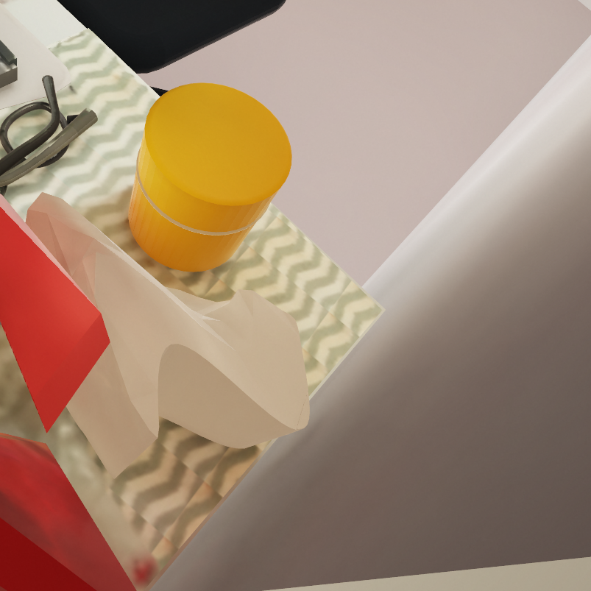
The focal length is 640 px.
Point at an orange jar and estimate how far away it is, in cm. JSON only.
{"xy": [148, 227], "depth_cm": 44.6}
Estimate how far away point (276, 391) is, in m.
0.37
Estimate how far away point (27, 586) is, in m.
0.18
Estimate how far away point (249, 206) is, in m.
0.40
